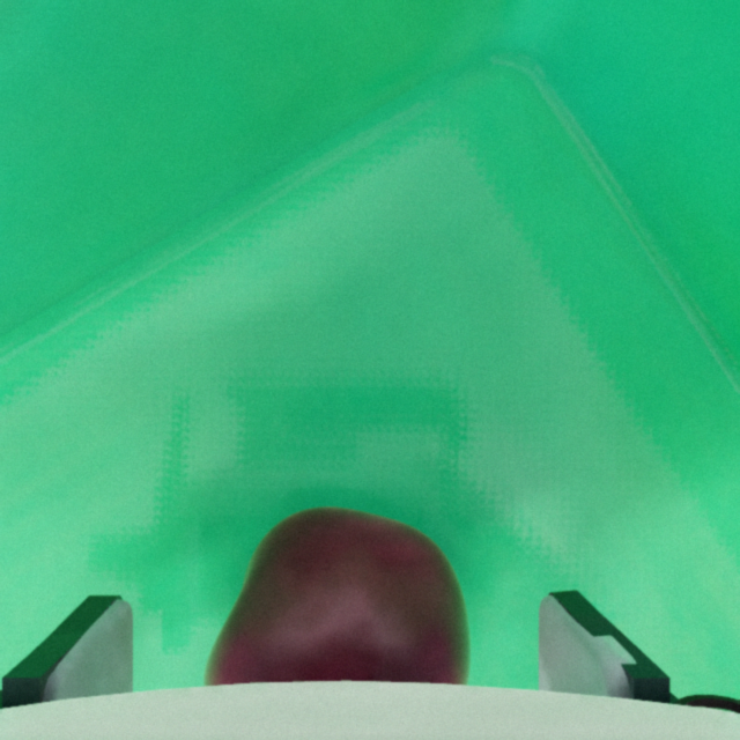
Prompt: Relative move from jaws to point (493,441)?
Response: Right: 3.7 centimetres, up: 4.0 centimetres, forward: 3.3 centimetres.

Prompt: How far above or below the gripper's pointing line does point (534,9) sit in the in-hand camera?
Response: Up: 14.2 centimetres.

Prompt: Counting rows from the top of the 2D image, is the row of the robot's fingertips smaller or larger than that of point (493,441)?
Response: Larger.

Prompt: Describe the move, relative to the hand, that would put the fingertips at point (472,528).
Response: Right: 3.2 centimetres, up: 1.9 centimetres, forward: 3.1 centimetres.

